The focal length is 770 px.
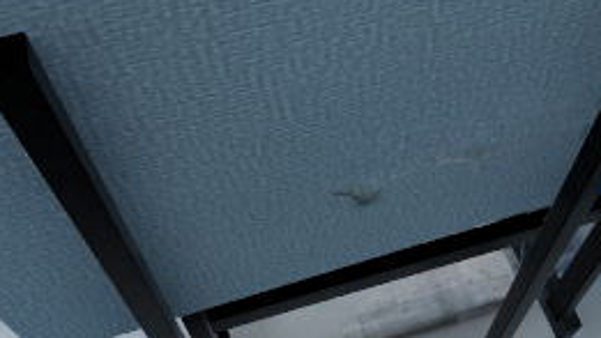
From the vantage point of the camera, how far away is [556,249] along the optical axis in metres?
0.750

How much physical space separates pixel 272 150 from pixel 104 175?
0.103 metres

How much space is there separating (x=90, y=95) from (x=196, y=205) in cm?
14.9

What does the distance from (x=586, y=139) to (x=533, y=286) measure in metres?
0.271

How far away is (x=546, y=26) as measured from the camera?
452 millimetres

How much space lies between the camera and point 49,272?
530 millimetres

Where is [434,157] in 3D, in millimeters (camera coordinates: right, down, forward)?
(96, -9, 556)

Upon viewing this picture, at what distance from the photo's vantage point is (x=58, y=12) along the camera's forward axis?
12.83 inches

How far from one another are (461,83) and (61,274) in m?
0.300

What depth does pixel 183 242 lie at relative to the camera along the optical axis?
1.809 feet

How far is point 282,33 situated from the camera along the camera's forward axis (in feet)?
1.259

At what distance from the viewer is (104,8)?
0.332 metres

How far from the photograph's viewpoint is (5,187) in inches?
16.85

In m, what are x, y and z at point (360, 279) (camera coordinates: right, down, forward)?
(0.065, 0.119, 0.863)

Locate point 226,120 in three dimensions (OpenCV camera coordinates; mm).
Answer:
(-42, -28, 437)

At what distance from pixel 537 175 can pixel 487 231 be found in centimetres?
24.9

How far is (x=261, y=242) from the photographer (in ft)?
1.939

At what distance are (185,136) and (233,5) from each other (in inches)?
4.21
